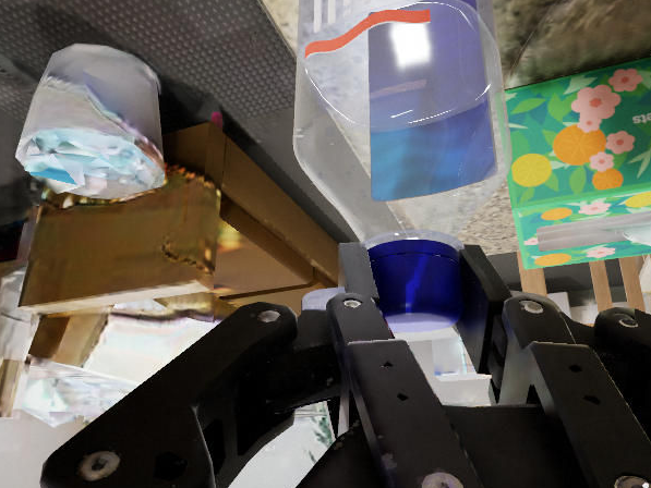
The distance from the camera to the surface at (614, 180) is 32.8 cm.
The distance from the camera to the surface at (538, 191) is 34.3 cm.
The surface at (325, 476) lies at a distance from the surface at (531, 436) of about 3.5 cm.
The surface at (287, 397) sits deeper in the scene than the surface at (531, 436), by 2.9 cm.
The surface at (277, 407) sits 12.0 cm from the camera.
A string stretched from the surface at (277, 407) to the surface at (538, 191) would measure 27.3 cm.
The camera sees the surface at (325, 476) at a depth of 8.1 cm.
